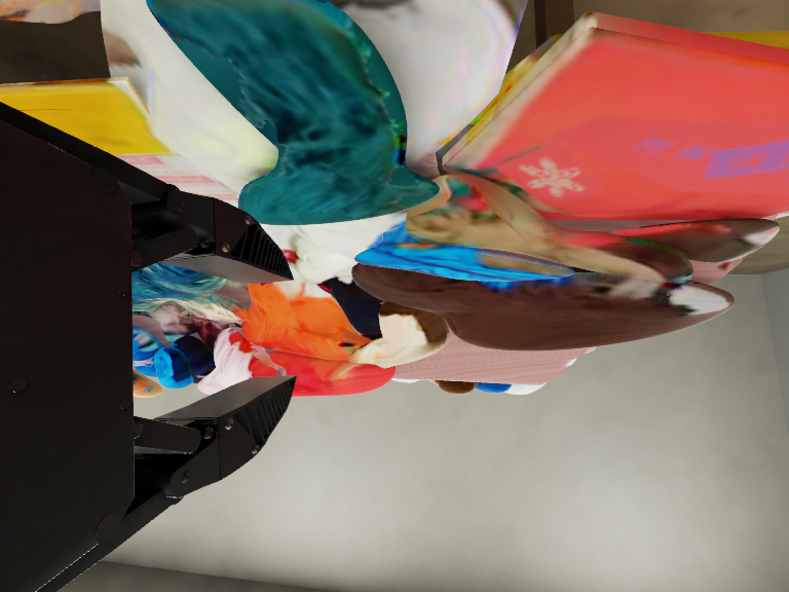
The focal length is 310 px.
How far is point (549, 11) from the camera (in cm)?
55.7
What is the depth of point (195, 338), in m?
0.615
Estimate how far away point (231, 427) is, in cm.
11.6
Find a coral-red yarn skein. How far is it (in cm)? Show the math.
Position in the image: (331, 371)
Edges: (328, 395), (333, 359)
Size in pixels = √((333 − 328)² + (395 − 359)²) = 36 px
Actual size ≈ 7.0 cm
Distance from the camera = focal length × actual size / size in pixels = 310 × 7.0 / 36 = 60.3 cm
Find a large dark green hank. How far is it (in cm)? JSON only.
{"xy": [320, 59], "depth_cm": 16.0}
